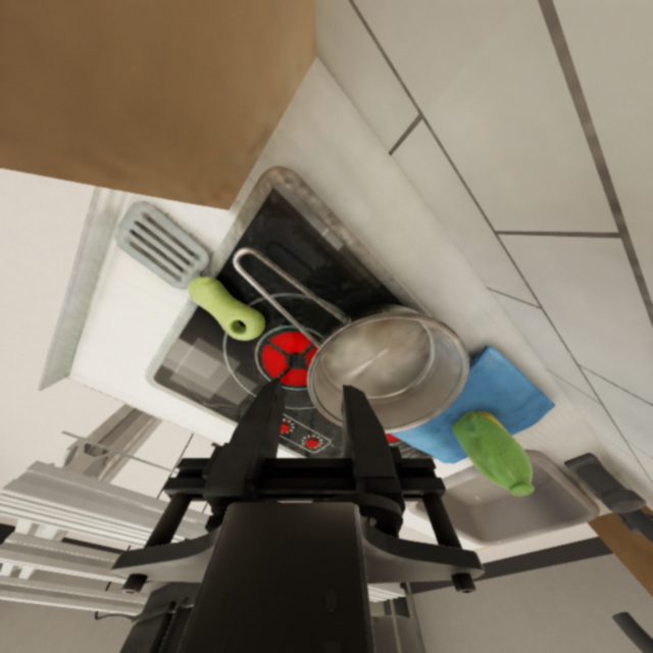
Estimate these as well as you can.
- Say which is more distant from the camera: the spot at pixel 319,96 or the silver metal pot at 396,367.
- the silver metal pot at 396,367
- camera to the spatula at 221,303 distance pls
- about 4.4 inches
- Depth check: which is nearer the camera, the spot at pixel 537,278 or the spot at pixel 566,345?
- the spot at pixel 537,278
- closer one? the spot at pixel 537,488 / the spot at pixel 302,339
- the spot at pixel 302,339
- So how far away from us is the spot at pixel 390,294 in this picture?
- about 4.7 inches
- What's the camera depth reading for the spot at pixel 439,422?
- about 6.6 inches
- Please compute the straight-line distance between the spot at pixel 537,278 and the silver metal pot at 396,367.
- about 3.6 inches
